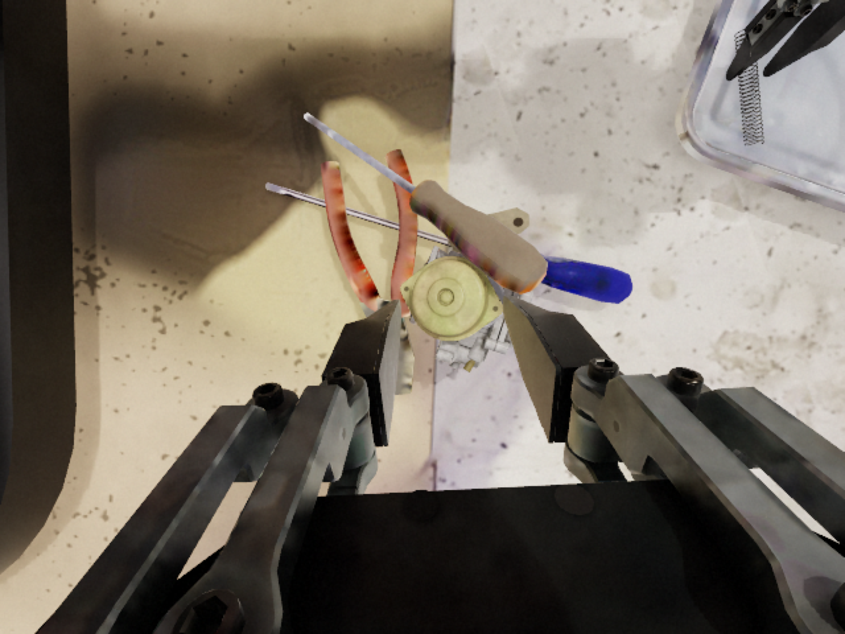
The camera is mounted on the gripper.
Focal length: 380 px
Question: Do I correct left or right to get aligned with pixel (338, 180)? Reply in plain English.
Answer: Compared with the jaws, pixel (338, 180) is off to the left.

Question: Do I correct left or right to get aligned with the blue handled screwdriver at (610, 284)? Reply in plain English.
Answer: Compared with the jaws, the blue handled screwdriver at (610, 284) is off to the right.

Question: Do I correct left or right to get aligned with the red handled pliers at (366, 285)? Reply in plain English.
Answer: Compared with the jaws, the red handled pliers at (366, 285) are off to the left.

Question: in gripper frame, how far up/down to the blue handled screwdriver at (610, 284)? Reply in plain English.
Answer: For the arm to point straight at the blue handled screwdriver at (610, 284), its up/down shift in the tool frame is 39 mm down.

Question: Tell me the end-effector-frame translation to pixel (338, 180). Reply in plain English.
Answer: In the end effector's frame, the offset from the fingertips to pixel (338, 180) is 77 mm left, 28 mm up and 177 mm forward.

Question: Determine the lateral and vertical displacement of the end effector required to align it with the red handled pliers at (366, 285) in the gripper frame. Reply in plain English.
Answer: To line the gripper up with the red handled pliers at (366, 285) in its own frame, it should move 56 mm left and 46 mm down.

